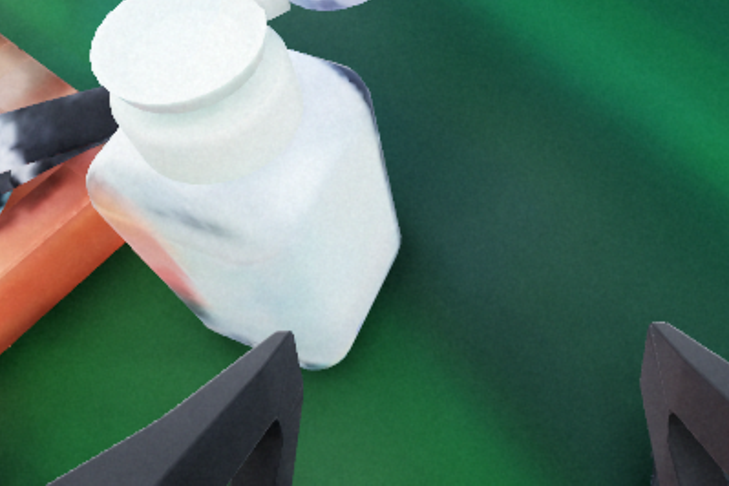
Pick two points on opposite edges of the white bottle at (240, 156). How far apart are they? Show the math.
Actual size ≈ 7.2 cm
Endpoints: (102, 149), (385, 165)
Size in pixels = √((385 - 102)² + (165 - 149)²) = 283 px
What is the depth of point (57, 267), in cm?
23.3
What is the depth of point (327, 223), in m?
0.172
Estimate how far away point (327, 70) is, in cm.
17.3
